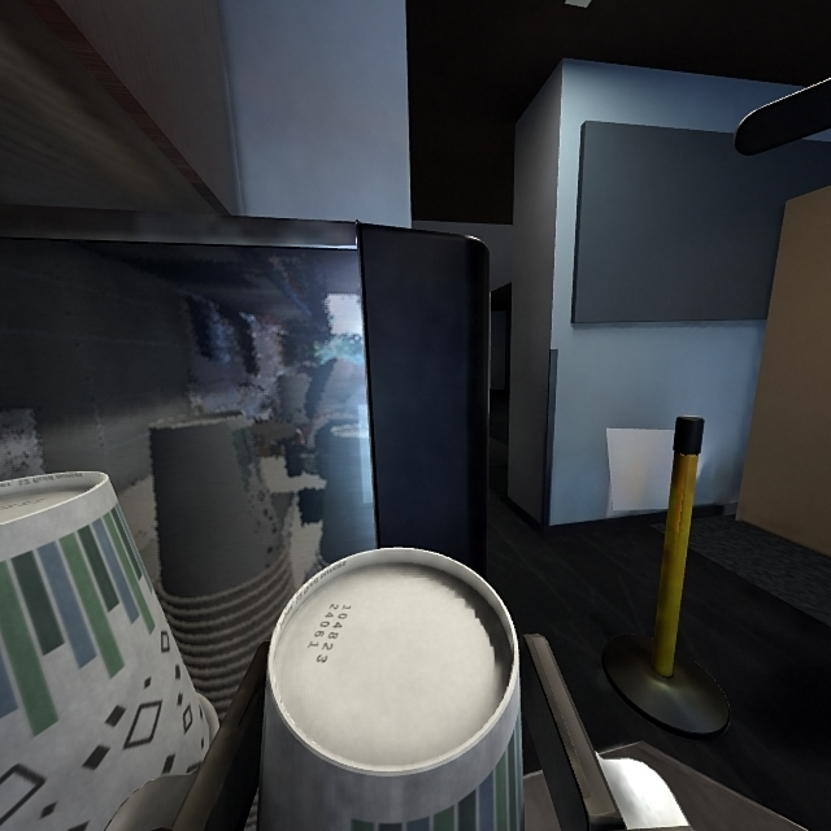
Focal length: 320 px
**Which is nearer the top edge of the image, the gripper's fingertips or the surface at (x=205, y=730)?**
The gripper's fingertips are closer to the top edge than the surface at (x=205, y=730).

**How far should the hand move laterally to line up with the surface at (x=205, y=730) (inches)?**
Left: 3 inches.

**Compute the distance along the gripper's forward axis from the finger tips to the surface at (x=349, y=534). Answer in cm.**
8 centimeters.

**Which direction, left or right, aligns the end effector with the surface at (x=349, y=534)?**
Left.

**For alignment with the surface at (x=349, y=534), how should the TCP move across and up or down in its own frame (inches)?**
Left: 1 inch / down: 1 inch.

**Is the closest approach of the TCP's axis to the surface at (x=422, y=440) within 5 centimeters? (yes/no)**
Yes.

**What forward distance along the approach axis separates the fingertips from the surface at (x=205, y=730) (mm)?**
6 millimeters.

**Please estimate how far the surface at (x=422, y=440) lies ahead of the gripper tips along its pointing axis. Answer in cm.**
10 centimeters.

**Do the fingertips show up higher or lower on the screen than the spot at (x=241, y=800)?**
The fingertips are higher in the image.

